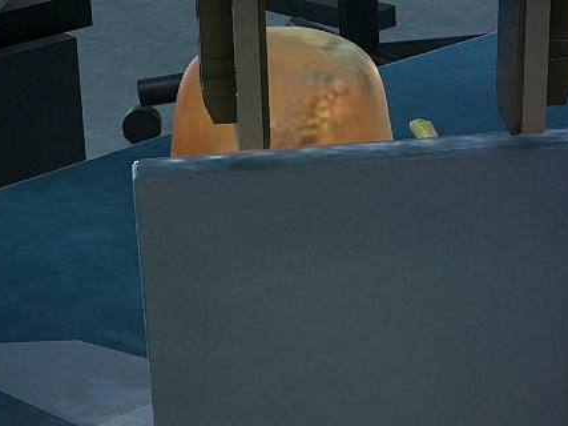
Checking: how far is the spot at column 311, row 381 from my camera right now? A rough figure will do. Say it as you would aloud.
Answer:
Forty-eight centimetres.
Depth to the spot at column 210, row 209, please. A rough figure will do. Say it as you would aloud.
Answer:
Forty-six centimetres.
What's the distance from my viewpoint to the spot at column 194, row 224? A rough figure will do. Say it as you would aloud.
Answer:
Forty-six centimetres.
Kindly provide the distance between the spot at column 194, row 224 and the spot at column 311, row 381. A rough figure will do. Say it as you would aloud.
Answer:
Five centimetres.
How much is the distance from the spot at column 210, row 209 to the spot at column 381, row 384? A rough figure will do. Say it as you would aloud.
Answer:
Six centimetres.
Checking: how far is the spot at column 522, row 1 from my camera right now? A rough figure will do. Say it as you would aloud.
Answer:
Forty-five centimetres.
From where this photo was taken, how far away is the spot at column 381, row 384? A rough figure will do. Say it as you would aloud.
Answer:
Forty-eight centimetres.
